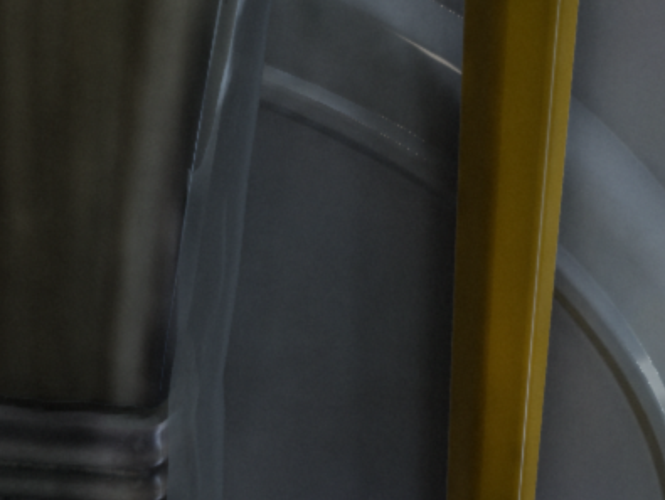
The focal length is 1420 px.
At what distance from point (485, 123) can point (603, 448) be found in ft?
0.129

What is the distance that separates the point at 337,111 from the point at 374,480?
38mm

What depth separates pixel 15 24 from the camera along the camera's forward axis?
0.286 feet

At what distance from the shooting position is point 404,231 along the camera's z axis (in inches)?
4.30

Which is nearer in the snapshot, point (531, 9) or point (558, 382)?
point (531, 9)

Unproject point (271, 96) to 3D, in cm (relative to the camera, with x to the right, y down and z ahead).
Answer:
(-0.4, -1.1, 10.2)

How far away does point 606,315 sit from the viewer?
113 millimetres

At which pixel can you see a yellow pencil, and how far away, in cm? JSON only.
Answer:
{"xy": [507, 83], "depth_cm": 9.3}

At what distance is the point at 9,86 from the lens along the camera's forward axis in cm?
8.9

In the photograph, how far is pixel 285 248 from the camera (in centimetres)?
11.1

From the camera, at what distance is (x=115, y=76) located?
3.50 inches

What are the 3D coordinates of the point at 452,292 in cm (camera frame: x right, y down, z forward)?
(0.9, 0.3, 11.3)

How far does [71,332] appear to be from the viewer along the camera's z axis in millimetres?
100

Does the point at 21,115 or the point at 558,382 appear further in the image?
the point at 558,382

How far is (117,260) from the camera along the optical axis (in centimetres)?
9.6

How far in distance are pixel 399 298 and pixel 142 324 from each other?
0.023 meters
